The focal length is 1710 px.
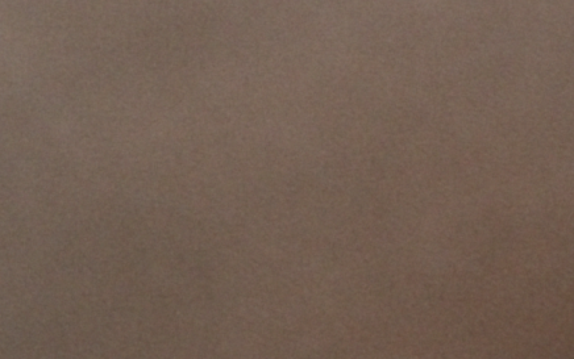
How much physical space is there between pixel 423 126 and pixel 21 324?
0.124m

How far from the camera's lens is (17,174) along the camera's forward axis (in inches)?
20.02

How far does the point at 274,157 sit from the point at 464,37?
0.251 ft

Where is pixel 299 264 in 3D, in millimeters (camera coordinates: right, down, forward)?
(3, 22, 443)

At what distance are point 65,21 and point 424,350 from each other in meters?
0.229

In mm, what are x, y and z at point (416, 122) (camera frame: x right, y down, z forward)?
(37, -16, 487)

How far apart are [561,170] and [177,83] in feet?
0.450

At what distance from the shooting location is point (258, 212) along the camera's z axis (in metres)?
0.466

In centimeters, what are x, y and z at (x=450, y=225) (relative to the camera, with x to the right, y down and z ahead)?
(4.3, 1.2, 44.3)

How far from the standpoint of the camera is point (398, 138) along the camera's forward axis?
0.482 meters

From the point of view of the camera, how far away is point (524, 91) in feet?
1.604

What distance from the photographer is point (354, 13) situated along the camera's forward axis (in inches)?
21.56

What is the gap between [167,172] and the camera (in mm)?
492

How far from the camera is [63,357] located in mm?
432

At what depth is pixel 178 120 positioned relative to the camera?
0.515m

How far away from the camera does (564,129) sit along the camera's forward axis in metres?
0.469
